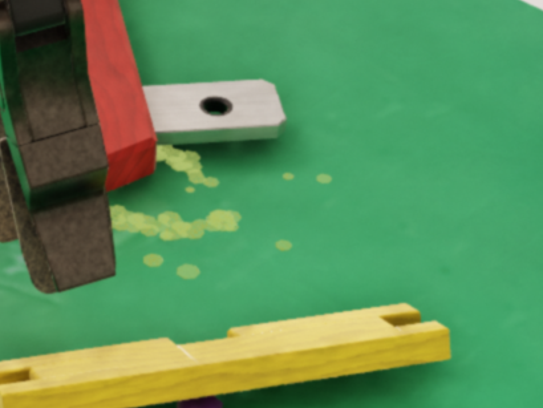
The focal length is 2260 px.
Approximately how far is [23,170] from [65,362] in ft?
0.243

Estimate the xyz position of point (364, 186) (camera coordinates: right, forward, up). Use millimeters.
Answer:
(26, 635, 5)

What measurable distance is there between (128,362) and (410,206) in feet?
0.384

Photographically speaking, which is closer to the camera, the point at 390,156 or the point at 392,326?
the point at 392,326

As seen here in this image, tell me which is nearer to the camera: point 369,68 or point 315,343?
point 315,343

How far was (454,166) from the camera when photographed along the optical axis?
2.118ft

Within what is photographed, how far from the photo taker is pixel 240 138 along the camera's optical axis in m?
0.639

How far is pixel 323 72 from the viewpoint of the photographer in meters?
0.677

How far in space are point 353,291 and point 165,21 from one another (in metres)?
0.133

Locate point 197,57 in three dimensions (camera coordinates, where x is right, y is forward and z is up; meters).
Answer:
(-0.022, 0.678, 0.044)

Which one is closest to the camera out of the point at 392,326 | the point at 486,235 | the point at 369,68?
the point at 392,326

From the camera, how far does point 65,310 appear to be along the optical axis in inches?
22.99

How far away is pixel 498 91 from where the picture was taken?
677 mm

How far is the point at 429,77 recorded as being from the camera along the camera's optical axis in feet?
2.229

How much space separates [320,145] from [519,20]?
0.315 feet

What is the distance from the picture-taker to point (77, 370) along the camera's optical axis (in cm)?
54.3

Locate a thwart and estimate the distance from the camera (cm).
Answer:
(93, 390), 53.2 cm

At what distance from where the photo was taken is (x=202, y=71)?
673 mm
